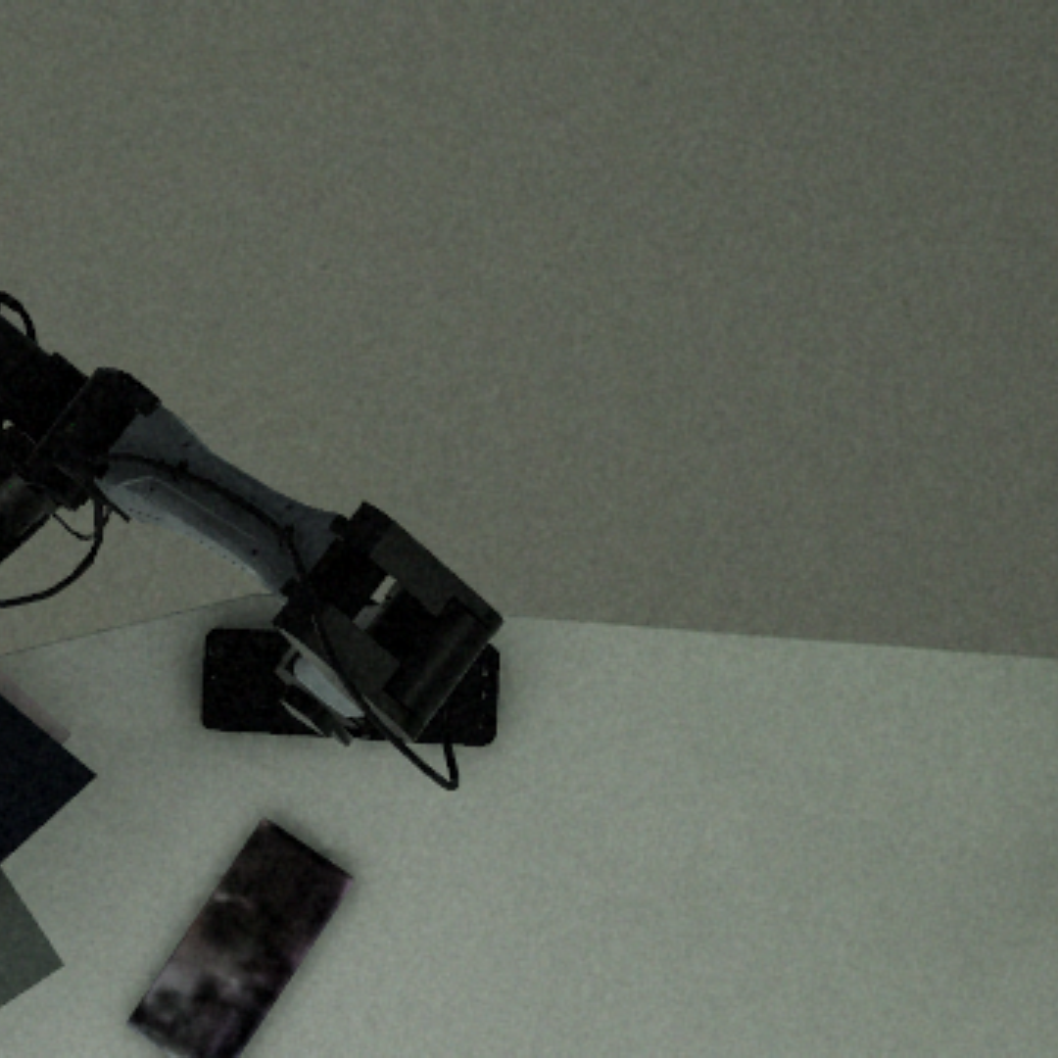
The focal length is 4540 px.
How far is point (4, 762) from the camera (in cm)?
293.0
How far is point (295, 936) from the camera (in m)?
3.054
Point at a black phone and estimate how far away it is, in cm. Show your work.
Position in the image: (227, 974)
Endpoints: (194, 920), (287, 982)
Span in pixels = sqrt((287 - 194)**2 + (982 - 920)**2) = 112 px
True span ~ 7.5 cm
Distance = focal length * true span / span in pixels = 4540 * 7.5 / 112 = 304.0 cm
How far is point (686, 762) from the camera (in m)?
3.093
